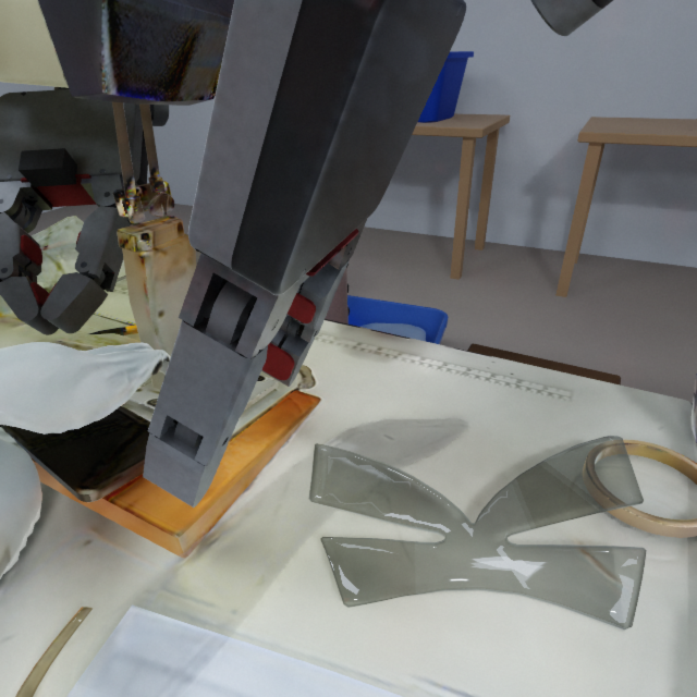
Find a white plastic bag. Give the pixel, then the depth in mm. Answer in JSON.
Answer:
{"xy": [71, 394], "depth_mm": 270}

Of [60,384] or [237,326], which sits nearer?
[237,326]

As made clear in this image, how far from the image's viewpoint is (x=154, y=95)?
0.32 m

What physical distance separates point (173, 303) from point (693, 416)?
46.0 cm

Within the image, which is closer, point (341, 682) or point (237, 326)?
point (237, 326)

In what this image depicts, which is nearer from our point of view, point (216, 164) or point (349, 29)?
point (349, 29)

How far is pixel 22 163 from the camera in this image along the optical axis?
445mm

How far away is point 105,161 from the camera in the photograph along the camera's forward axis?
1.559 ft

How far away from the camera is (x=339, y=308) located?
912 mm

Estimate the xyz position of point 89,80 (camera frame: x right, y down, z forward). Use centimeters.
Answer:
(-15.6, -16.2, 28.9)

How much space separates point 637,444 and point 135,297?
0.43 metres

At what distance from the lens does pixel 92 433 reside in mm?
378

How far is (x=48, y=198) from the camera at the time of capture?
1.619 feet

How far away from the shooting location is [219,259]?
184 mm

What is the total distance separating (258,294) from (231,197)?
0.141 ft

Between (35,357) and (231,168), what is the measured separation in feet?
0.60

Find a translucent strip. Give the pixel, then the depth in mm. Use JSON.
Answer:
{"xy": [35, 679], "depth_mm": 256}

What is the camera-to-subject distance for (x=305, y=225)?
170 millimetres

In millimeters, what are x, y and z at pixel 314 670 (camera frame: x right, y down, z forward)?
(-18, 173, 258)
